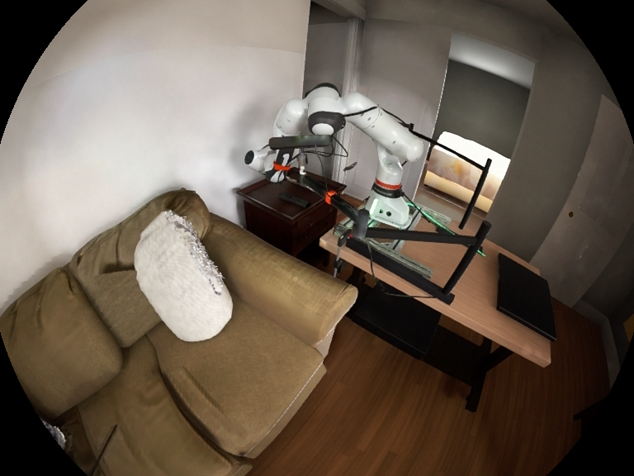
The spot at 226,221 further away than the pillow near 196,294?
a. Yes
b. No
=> a
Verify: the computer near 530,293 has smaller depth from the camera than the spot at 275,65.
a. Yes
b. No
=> a
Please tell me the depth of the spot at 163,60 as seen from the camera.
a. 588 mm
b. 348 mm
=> a
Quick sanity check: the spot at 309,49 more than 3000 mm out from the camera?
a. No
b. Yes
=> a
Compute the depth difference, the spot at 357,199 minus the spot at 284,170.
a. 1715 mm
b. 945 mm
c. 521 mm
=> a
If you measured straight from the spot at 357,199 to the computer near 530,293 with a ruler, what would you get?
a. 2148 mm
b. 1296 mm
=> a
